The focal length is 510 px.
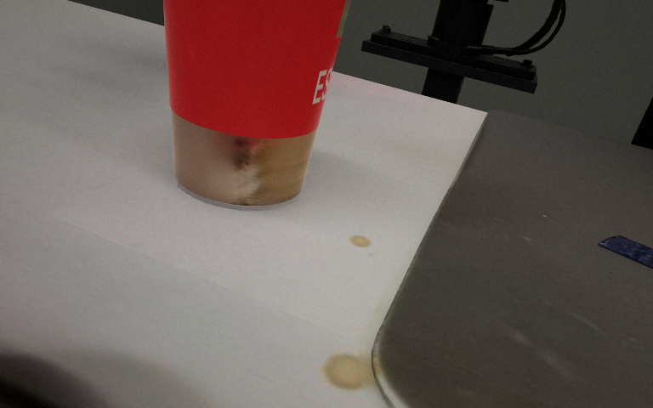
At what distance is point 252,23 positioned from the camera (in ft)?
0.571

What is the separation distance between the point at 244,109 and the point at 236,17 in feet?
0.108

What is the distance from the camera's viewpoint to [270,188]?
213 millimetres

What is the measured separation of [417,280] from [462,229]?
56mm

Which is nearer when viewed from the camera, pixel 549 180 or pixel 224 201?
pixel 224 201

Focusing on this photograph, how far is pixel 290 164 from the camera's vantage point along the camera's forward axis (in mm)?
213

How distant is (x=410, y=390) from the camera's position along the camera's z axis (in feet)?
0.449

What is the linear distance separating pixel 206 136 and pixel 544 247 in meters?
0.155

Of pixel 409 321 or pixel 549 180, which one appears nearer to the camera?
pixel 409 321

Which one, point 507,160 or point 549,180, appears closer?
point 549,180

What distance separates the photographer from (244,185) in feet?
0.682

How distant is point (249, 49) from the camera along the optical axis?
0.179 meters

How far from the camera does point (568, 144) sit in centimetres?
40.3

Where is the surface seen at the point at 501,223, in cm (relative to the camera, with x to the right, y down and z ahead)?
(8.4, 0.9, 24.5)

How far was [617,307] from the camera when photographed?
7.68 inches

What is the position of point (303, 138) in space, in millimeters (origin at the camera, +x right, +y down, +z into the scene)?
(-10, -27, 211)

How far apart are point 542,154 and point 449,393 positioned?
0.884ft

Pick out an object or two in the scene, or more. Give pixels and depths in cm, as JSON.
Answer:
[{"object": "dark blue strip", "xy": [633, 251], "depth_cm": 24.1}]
